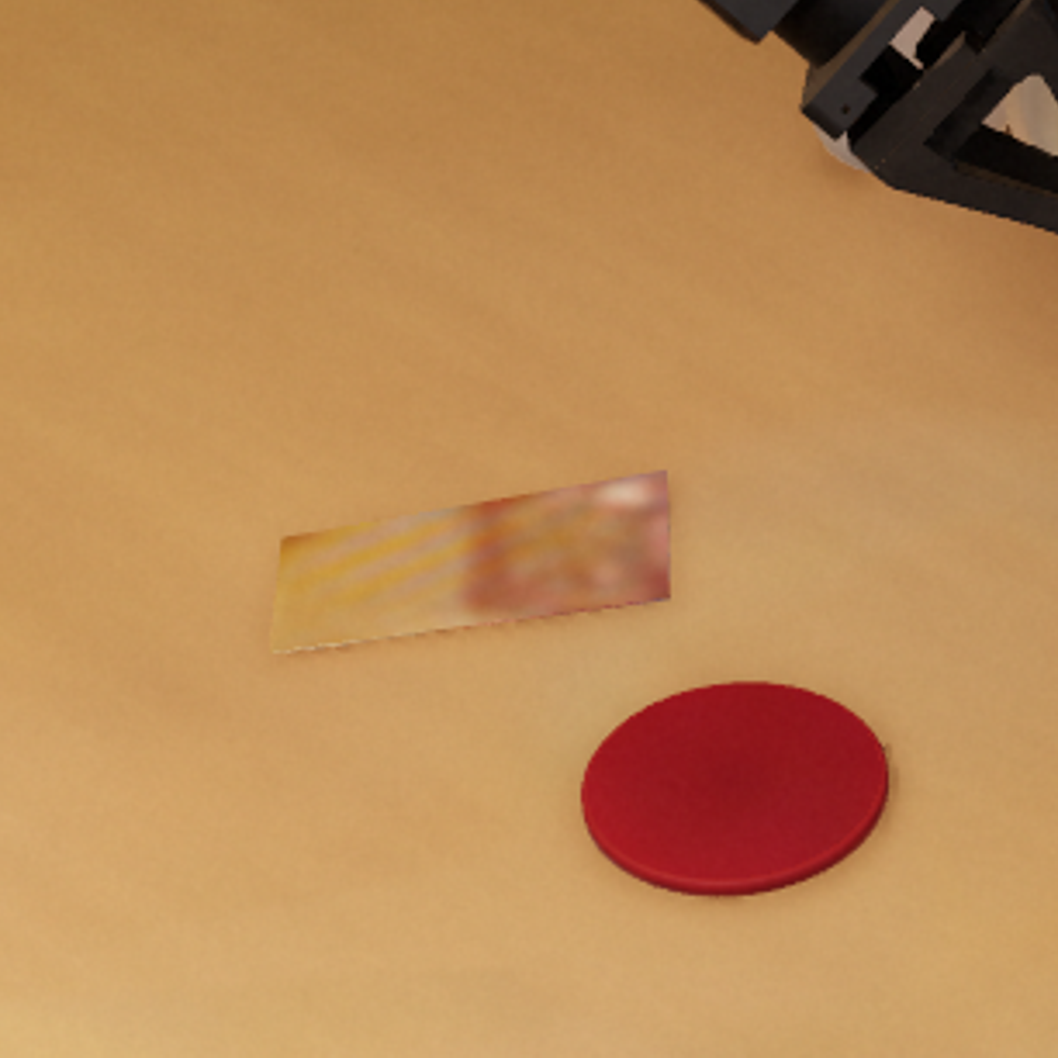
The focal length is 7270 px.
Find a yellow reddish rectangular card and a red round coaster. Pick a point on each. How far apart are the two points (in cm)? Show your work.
Yellow reddish rectangular card: at (541, 579), depth: about 219.9 cm
Red round coaster: at (700, 803), depth: about 210.6 cm
Gap in the image plane: about 8.0 cm
Depth gap = 219.9 - 210.6 = 9.3 cm
Distance = sqrt(gap in the image plane^2 + depth gap^2) = sqrt(8.0^2 + 9.3^2) = 12.3 cm
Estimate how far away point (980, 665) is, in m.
2.16
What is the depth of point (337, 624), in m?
2.19
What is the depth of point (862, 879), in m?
2.08
